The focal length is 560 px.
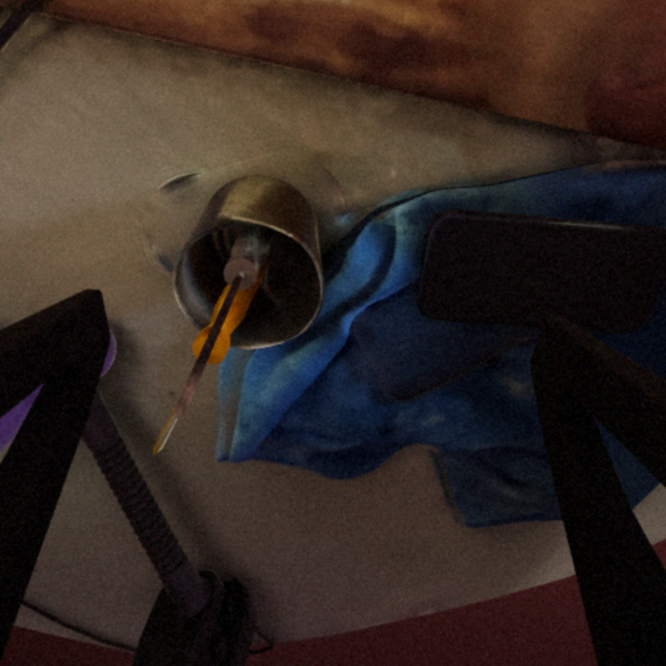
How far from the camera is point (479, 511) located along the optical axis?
474mm

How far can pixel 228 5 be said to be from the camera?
11.24 inches

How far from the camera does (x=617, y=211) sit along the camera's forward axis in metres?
0.36

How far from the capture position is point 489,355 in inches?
15.87

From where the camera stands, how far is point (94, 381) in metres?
0.12

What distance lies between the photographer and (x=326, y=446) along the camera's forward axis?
43.7 cm

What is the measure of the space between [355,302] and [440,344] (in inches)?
2.86

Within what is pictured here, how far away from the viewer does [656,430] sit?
0.264ft

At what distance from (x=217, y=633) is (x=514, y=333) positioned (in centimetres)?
32.2

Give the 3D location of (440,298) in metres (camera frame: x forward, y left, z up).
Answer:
(0.364, -0.069, 0.028)

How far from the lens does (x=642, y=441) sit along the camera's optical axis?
0.08 metres

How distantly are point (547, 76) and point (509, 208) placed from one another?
0.09 m

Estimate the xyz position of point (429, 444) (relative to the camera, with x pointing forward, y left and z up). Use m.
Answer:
(0.432, -0.070, -0.071)

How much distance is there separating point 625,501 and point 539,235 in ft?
0.87
